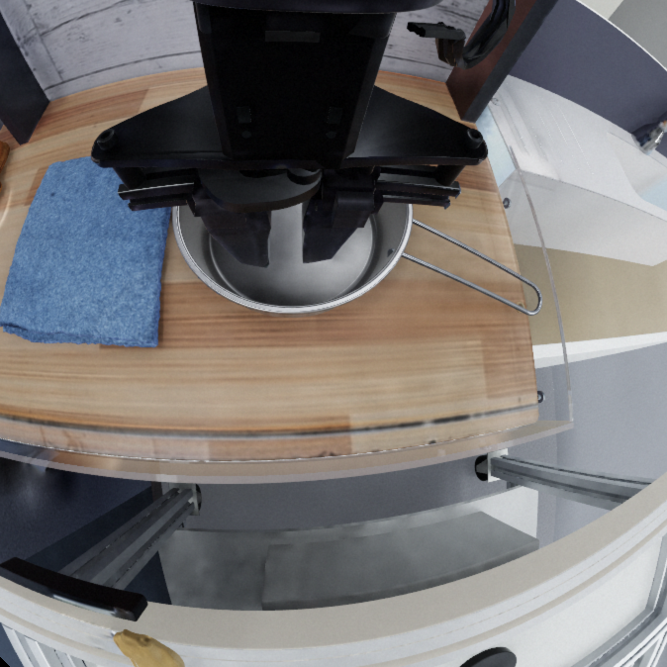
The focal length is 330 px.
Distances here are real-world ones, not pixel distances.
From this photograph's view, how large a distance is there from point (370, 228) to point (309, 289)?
0.148 ft

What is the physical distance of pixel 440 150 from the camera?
0.227 feet

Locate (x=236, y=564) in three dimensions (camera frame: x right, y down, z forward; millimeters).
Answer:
(-151, 354, 408)

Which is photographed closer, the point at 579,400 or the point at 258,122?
the point at 258,122

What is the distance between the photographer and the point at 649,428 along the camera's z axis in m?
0.766

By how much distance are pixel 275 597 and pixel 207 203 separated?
1.242ft

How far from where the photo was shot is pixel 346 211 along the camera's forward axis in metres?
0.084

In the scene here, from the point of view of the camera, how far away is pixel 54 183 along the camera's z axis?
0.449ft

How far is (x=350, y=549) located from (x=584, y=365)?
0.817 meters

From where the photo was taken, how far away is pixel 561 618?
0.165 m

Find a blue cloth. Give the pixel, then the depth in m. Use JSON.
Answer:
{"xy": [59, 293], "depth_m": 0.127}

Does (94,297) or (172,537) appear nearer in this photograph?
(94,297)

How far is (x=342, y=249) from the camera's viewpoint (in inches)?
6.11

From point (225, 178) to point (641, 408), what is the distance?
52.43 inches

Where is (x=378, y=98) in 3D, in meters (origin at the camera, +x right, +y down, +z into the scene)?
(0.011, -0.060, 0.070)

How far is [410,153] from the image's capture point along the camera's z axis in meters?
0.068

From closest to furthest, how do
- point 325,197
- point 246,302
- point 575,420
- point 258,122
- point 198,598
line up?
point 258,122, point 325,197, point 246,302, point 198,598, point 575,420

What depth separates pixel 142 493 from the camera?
0.501 m
